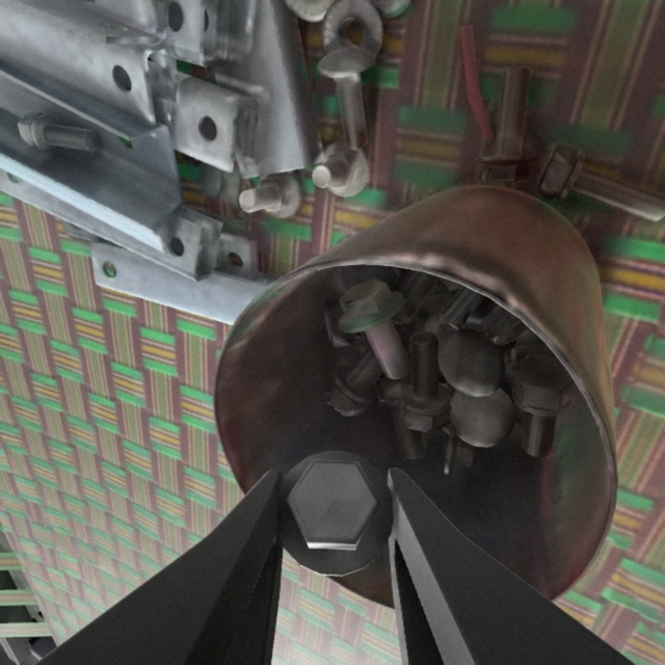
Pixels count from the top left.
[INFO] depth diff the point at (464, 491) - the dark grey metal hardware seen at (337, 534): 10.1 centimeters
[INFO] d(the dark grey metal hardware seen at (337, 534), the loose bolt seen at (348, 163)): 17.9 centimeters
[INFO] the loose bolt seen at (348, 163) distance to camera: 22.7 centimeters
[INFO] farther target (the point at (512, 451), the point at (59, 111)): the point at (59, 111)
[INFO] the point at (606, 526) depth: 10.6 centimeters
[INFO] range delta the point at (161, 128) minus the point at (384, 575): 6.6 centimeters
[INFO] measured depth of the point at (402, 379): 19.8 centimeters
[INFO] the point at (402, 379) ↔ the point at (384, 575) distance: 7.2 centimeters
